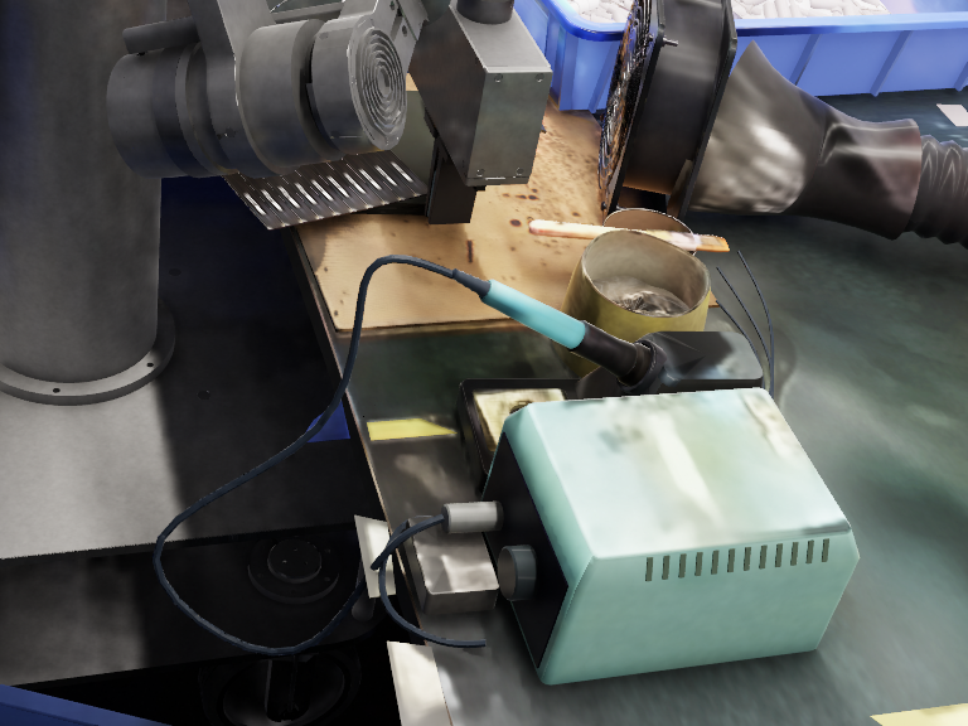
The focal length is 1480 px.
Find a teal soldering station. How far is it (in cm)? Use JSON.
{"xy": [736, 542], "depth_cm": 73.4}
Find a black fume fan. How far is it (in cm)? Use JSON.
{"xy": [667, 81], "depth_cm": 101.7}
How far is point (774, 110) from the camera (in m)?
1.044
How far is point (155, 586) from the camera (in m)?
1.376
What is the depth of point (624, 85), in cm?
107.8
